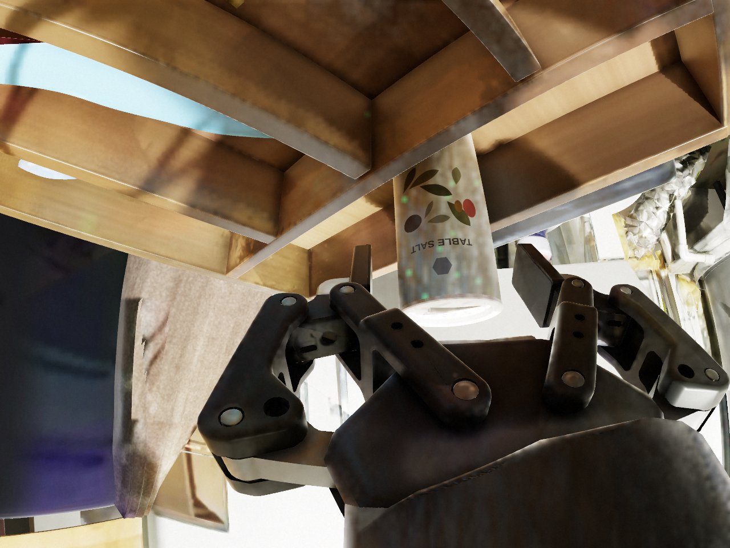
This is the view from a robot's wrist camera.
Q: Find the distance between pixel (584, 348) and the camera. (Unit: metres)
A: 0.081 metres.
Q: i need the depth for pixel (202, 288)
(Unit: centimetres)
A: 78.9 centimetres.
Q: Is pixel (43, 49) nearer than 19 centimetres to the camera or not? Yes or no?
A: Yes.
